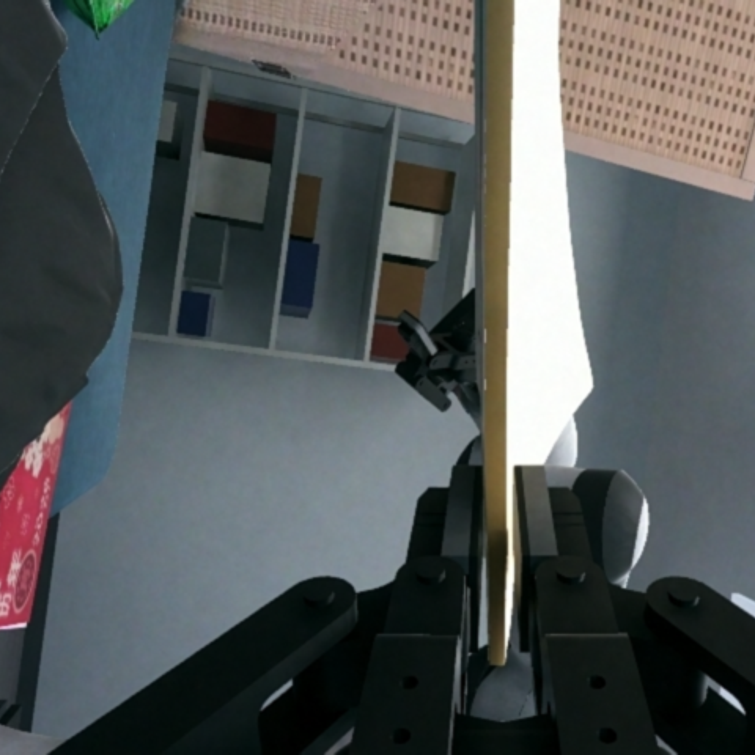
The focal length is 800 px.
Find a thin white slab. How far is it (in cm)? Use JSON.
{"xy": [527, 176], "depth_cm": 22.6}
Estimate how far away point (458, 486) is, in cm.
16.7
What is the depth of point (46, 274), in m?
0.469
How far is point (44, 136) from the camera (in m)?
0.461
